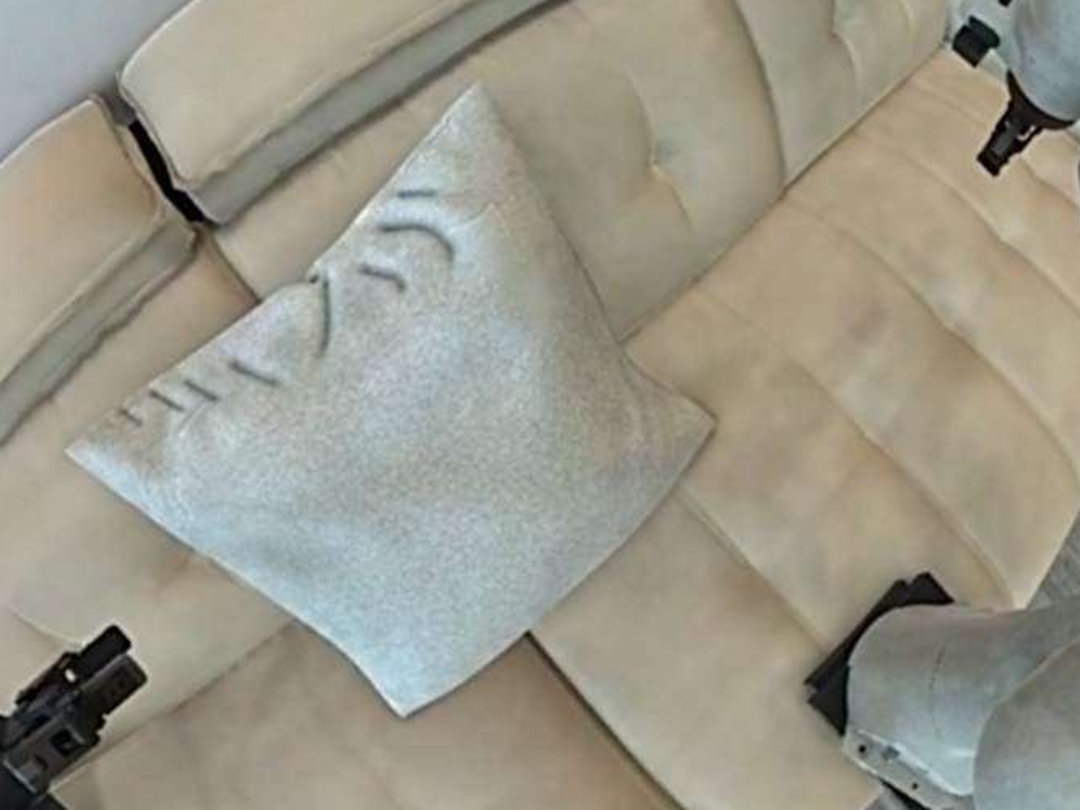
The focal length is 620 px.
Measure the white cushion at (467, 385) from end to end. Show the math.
Actual size ~ 35.1 cm
Opposite edges: (248, 582), (591, 276)
Size in pixels = sqrt((591 - 248)**2 + (582 - 276)**2) = 460 px
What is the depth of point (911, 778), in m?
0.365
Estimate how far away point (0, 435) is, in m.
0.454
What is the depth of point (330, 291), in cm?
41.9
